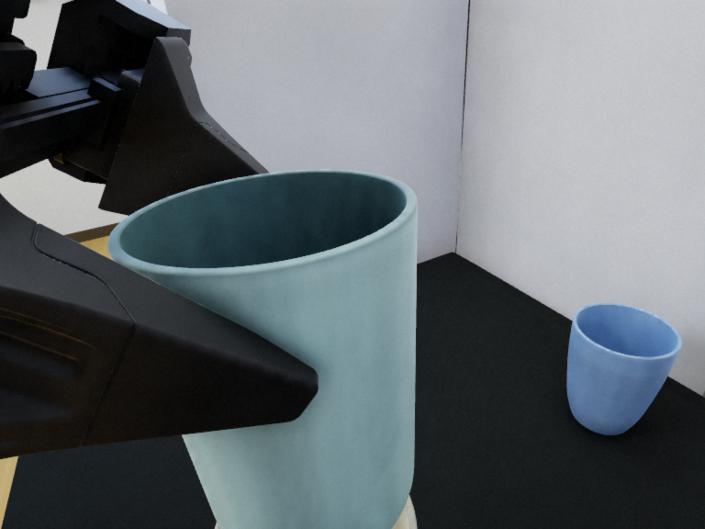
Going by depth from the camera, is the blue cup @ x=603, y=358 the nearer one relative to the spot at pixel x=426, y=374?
Yep

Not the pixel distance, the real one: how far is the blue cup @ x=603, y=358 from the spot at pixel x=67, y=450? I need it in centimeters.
51.3

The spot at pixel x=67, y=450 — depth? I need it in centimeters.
42.0

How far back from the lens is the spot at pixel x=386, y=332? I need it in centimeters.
8.8

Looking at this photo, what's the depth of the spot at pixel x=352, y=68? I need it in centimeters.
53.1

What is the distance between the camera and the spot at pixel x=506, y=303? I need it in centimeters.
58.4

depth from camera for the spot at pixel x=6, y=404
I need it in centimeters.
6.0

